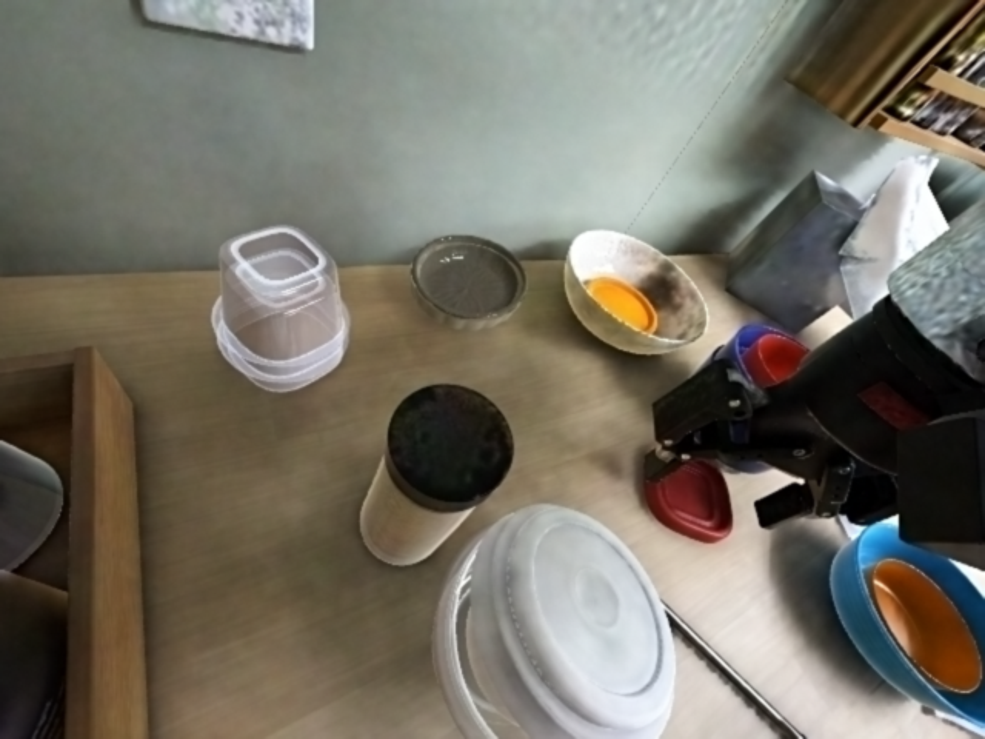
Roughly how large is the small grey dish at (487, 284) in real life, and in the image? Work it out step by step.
Actual size ≈ 9.9 cm
Edges: (411, 275), (526, 289)
Size in the image = √((526 − 411)² + (289 − 275)²) = 116 px
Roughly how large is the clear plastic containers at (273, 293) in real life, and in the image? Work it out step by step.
Actual size ≈ 8.1 cm
Edges: (256, 231), (296, 373)
Size in the image = √((296 − 256)² + (373 − 231)²) = 148 px
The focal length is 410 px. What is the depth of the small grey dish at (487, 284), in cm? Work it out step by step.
Distance from the camera = focal length × actual size ÷ size in the image = 410 × 9.9 ÷ 116 = 35.0 cm
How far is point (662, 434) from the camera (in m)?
0.243
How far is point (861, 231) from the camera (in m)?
0.419
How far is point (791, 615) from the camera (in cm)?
28.4
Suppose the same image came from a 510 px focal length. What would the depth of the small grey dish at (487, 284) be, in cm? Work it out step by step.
Distance from the camera = focal length × actual size ÷ size in the image = 510 × 9.9 ÷ 116 = 43.5 cm
